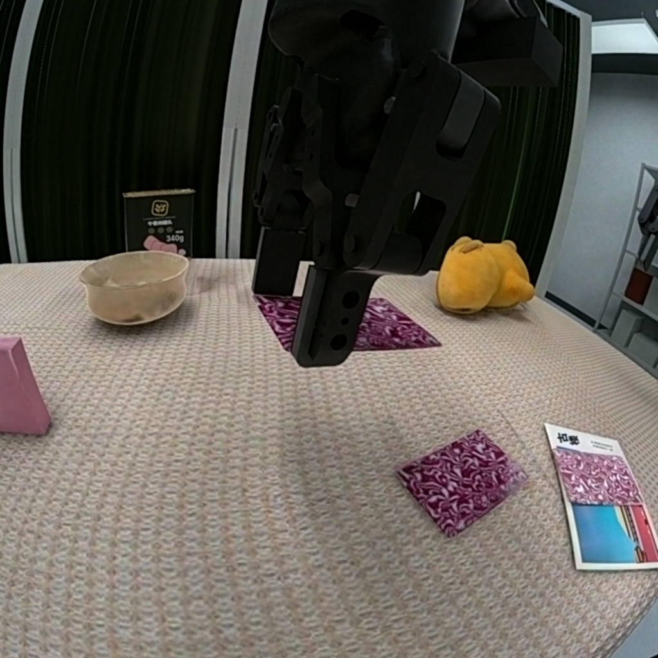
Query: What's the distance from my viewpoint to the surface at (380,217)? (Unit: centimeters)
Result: roughly 7.3 centimetres
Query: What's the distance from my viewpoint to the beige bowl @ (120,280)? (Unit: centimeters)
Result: roughly 33.0 centimetres
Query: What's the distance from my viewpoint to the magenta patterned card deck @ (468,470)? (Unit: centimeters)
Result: roughly 19.0 centimetres
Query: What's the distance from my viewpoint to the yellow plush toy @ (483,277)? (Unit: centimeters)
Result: roughly 39.2 centimetres
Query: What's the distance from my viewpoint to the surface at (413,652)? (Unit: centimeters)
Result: roughly 8.9 centimetres
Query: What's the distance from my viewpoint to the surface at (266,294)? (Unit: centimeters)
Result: roughly 16.9 centimetres
